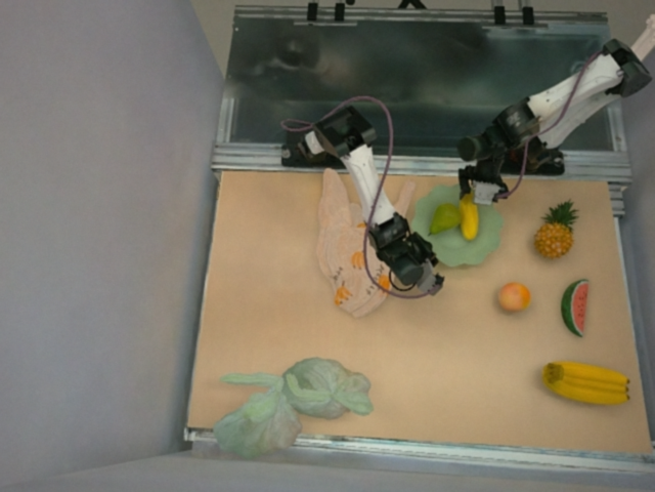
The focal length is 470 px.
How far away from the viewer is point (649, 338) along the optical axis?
1.222 m

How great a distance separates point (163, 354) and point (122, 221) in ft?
1.201

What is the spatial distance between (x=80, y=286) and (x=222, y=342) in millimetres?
499

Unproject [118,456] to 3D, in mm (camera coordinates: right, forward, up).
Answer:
(-415, 934, -417)

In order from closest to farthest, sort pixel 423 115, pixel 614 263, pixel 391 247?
pixel 391 247 → pixel 614 263 → pixel 423 115

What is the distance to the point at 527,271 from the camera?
1263 mm

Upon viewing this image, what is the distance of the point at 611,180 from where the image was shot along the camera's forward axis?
1334 mm

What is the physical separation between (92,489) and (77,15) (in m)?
0.717

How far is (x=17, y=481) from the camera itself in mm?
666

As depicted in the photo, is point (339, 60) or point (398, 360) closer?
point (398, 360)

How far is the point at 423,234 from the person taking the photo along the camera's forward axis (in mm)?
1272

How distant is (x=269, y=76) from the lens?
148.5 centimetres

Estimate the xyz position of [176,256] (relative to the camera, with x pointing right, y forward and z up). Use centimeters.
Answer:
(-37.6, 117.5, -2.7)

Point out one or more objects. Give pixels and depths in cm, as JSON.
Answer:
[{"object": "light green plastic bag", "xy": [313, 379], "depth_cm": 108.3}, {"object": "pineapple", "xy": [556, 229], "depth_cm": 121.2}, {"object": "peach", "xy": [508, 295], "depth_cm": 117.9}, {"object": "watermelon slice", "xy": [575, 324], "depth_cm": 119.2}]

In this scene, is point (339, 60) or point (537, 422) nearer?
point (537, 422)

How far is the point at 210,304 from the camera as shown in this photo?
4.155 ft

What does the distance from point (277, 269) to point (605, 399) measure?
86.2 centimetres

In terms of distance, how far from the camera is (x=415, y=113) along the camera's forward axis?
56.05 inches
